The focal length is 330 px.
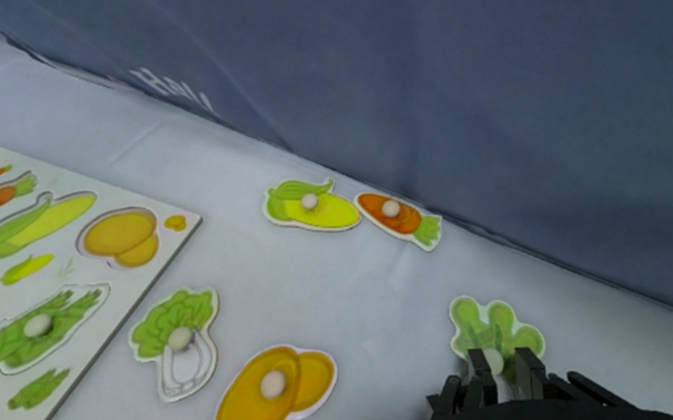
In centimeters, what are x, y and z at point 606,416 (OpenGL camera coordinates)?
(9.2, -7.0, -10.6)

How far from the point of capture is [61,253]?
29.0 centimetres

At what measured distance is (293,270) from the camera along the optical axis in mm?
247

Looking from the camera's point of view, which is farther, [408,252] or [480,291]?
[408,252]

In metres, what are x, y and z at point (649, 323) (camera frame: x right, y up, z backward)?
(0.189, -0.069, -0.177)

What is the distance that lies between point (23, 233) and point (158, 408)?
19.2 centimetres

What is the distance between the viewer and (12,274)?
0.948 ft

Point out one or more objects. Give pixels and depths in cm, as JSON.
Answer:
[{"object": "vegetable puzzle board", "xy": [26, 221], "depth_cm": 31.8}]

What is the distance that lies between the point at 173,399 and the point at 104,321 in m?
0.073

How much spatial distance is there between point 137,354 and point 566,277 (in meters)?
0.274

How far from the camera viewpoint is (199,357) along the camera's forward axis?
230 millimetres

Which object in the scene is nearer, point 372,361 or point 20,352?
point 372,361

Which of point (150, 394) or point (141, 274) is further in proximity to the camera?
point (141, 274)

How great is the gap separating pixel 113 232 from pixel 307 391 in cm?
19.6

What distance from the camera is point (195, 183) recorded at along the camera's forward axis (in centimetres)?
30.8

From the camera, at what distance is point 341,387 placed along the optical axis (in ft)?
0.671

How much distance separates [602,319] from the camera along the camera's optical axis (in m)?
0.185

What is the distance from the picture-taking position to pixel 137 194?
0.307 metres
